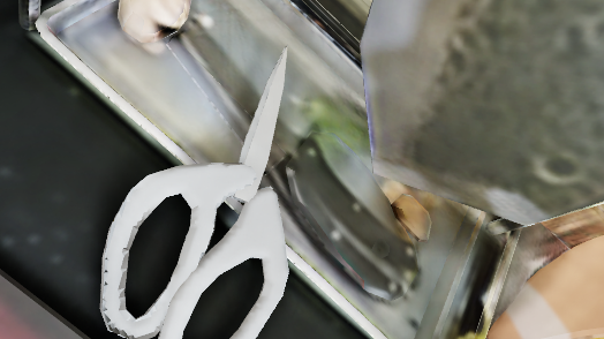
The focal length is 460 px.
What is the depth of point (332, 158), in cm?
30.6
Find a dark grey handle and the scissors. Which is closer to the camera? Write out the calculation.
Dark grey handle: pixel (325, 159), depth ≈ 30.2 cm
Scissors: pixel (186, 284), depth ≈ 22.2 cm
Comparison: 22.2 < 30.2
Closer to the camera: scissors
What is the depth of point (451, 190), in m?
0.197
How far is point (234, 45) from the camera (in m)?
0.312
